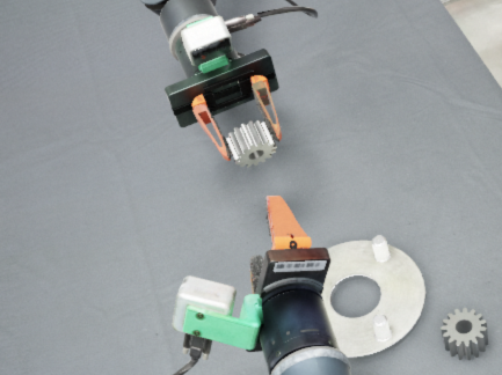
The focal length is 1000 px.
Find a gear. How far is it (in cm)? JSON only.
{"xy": [466, 342], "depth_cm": 91.1}
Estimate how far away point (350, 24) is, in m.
1.270
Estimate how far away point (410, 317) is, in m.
0.958
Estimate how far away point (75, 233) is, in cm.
110.4
